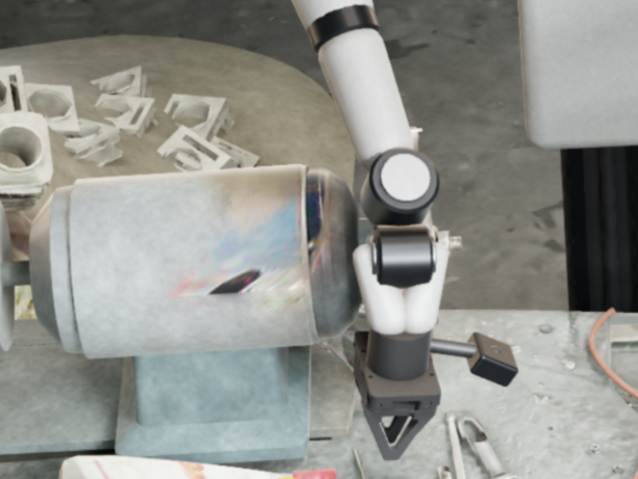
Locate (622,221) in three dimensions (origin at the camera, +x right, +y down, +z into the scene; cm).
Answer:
(34.0, -2.0, 356.9)

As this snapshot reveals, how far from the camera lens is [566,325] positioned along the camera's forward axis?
3289 millimetres

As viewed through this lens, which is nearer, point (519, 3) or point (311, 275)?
point (311, 275)

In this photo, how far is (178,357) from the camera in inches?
121.86

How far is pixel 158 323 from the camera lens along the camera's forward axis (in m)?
3.03

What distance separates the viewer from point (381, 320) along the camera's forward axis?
2.87m

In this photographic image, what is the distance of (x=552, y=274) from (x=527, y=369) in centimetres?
151.6

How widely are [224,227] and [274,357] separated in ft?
0.53

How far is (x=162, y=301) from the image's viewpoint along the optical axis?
9.903ft

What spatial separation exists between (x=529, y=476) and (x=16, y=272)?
1.763ft

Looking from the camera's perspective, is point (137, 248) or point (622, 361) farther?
point (622, 361)

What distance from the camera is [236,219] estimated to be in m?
3.02

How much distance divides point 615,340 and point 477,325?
14.3 centimetres

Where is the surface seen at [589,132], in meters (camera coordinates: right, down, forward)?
(0.284, -0.112, 3.342)

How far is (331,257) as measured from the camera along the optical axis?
3.01 m

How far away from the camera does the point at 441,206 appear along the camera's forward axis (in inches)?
193.37

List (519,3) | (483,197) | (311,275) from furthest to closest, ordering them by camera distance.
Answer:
(483,197) → (519,3) → (311,275)
